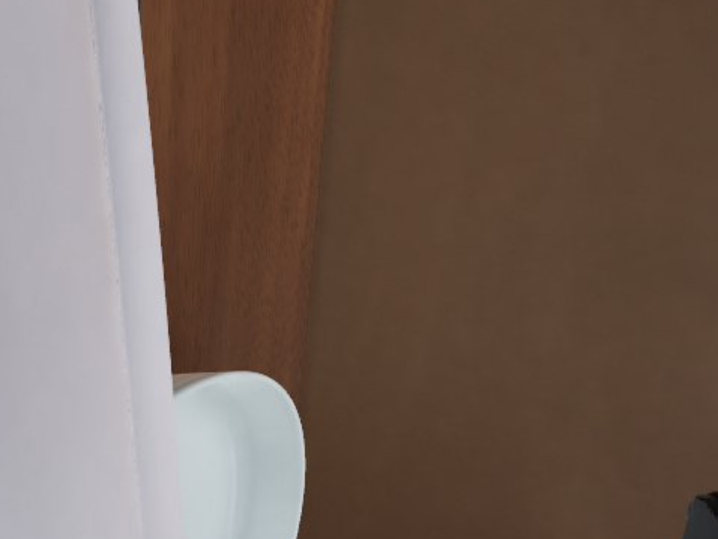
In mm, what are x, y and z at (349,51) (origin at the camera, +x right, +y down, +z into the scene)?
(-4, -86, 475)

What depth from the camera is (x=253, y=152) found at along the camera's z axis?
1.381 feet

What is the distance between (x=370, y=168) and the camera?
1.648 feet

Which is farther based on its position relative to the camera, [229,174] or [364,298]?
[364,298]

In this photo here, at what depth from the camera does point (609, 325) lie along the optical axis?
50.9cm

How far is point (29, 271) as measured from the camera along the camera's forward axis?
0.198 feet

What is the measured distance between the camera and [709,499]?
0.093 meters

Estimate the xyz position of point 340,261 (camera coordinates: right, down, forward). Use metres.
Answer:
(-0.008, -0.003, 0.534)

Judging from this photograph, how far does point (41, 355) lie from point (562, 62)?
1.341 ft

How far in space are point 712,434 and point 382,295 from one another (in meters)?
0.151

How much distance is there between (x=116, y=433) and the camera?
6.8 cm

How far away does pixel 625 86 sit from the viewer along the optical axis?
1.474 feet

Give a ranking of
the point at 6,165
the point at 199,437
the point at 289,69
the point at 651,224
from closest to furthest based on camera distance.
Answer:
the point at 6,165
the point at 199,437
the point at 289,69
the point at 651,224

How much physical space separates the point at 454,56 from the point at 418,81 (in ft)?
0.061

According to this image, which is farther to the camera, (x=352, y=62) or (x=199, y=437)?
(x=352, y=62)

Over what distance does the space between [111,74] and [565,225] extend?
0.422 meters

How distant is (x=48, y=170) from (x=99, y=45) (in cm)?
2.0

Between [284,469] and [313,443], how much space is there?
21.5 cm

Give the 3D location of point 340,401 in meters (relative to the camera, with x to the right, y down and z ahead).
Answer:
(-0.009, 0.063, 0.579)

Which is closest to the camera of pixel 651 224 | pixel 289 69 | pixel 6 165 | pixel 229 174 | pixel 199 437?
pixel 6 165

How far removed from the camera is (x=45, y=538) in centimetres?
6.4

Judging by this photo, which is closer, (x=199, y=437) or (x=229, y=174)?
(x=199, y=437)

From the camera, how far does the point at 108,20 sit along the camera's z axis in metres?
0.078
